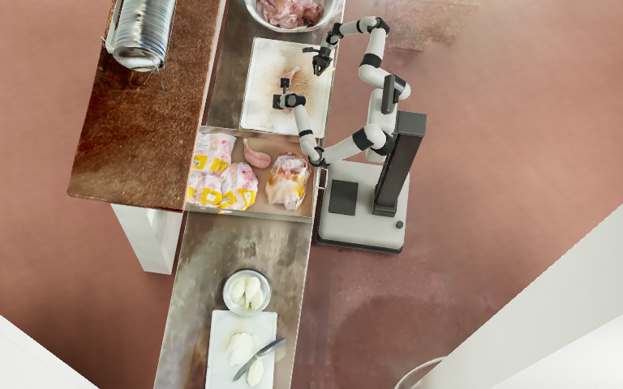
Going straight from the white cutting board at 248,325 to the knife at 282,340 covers 0.17 m.
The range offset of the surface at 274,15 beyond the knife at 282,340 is 0.55 m.
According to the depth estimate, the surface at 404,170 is 4.10 m from the camera.
